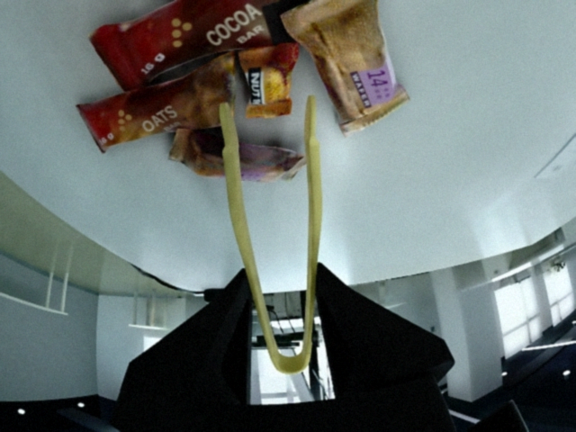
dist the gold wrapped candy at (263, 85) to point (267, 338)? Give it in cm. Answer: 12.0 cm
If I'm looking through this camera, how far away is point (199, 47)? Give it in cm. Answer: 7.8 cm
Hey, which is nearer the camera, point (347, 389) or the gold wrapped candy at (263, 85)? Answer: point (347, 389)
